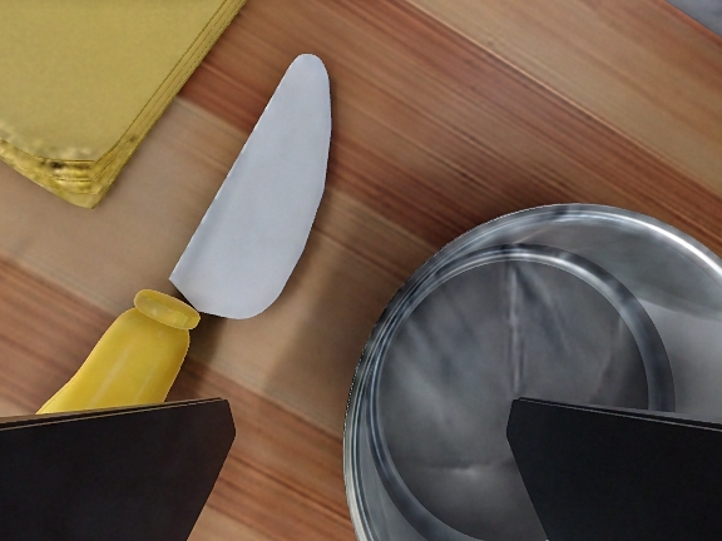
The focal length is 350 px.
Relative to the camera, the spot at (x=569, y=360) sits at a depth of 10.0 cm.
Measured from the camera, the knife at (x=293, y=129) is 9.7 cm away.
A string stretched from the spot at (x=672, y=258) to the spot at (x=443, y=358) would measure 6.0 cm.
